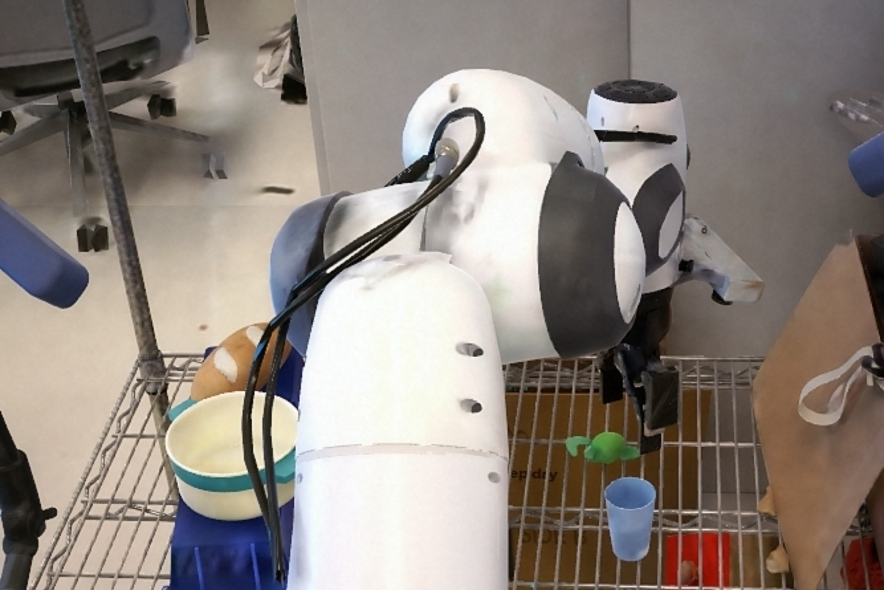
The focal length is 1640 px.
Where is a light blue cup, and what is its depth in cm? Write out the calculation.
Position in the image: (624, 523)
Endpoints: (630, 477), (630, 560)
Size in the image = 560 − 477 = 83 px
Actual size ≈ 8.2 cm
Depth = focal length × actual size / size in the image = 1640 × 8.2 / 83 = 162.0 cm
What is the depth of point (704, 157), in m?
2.439
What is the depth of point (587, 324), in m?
0.893
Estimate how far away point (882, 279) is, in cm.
171.6
